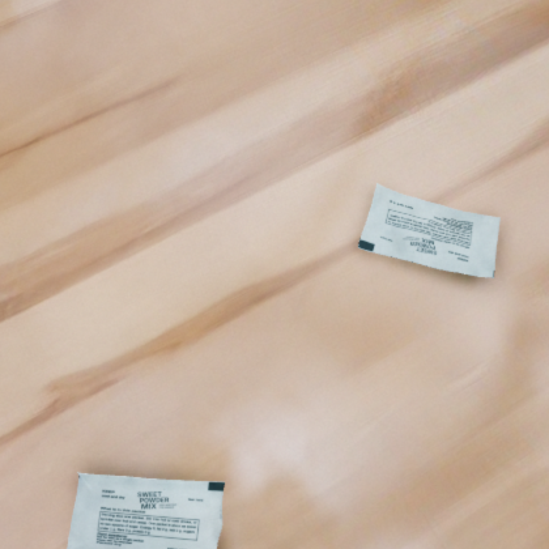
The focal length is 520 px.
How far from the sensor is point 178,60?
26.2 centimetres

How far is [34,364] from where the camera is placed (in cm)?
21.3

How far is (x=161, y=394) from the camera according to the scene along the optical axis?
217 mm

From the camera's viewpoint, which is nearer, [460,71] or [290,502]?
[290,502]

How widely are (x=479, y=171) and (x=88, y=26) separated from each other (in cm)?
20.7

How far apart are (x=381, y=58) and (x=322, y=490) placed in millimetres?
211

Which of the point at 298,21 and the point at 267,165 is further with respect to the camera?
the point at 298,21

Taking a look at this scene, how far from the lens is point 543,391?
0.238 m

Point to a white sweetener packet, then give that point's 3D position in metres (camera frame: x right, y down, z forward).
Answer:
[103, 509], at (-0.068, 0.094, 0.199)

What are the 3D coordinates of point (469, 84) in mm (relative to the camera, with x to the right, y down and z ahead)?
(97, -96, 277)

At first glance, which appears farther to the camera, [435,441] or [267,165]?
[267,165]

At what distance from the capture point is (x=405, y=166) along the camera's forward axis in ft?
0.854

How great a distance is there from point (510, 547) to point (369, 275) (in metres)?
0.126

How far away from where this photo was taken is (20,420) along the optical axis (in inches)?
8.13

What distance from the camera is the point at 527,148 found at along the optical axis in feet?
0.889

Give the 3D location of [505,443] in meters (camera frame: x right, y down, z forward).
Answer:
(0.097, 0.073, 0.229)

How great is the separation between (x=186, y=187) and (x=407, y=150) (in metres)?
0.109

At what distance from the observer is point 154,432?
212 mm
